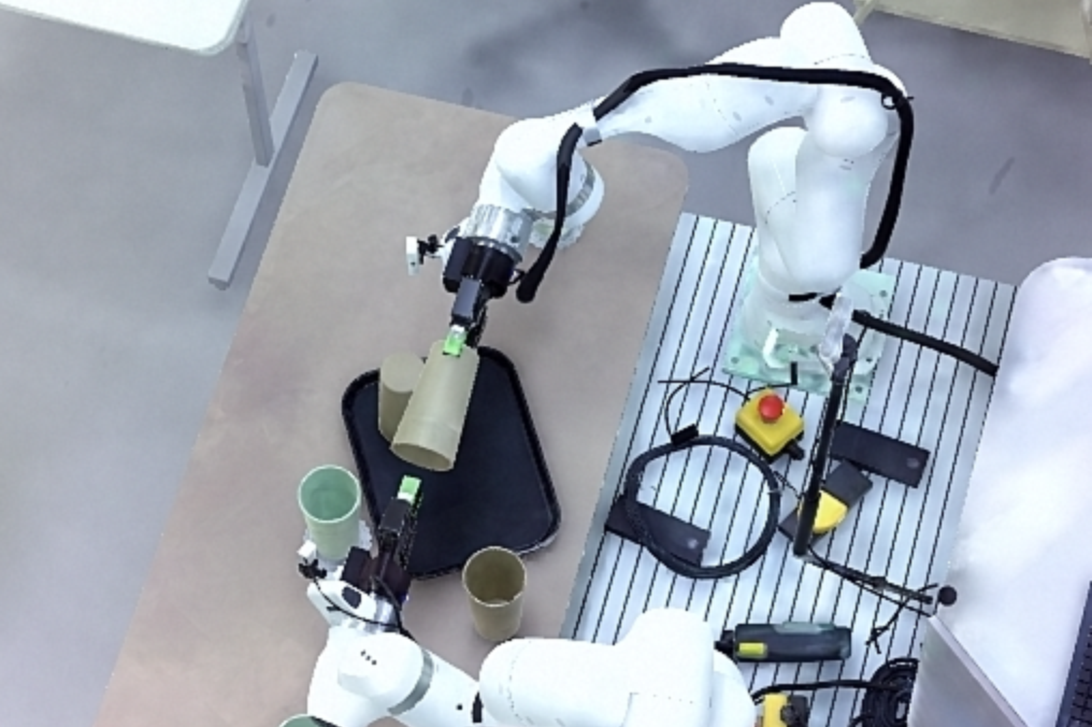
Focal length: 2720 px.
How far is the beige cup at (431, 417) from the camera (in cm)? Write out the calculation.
True span ≈ 15.8 cm
Edges: (419, 466), (447, 354)
Span in pixels = √((447 - 419)² + (466 - 354)²) = 115 px
Depth = focal length × true span / span in pixels = 2720 × 15.8 / 115 = 373.7 cm
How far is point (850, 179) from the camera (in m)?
3.767
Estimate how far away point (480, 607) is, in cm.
374.4
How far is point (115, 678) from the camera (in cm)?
387.3
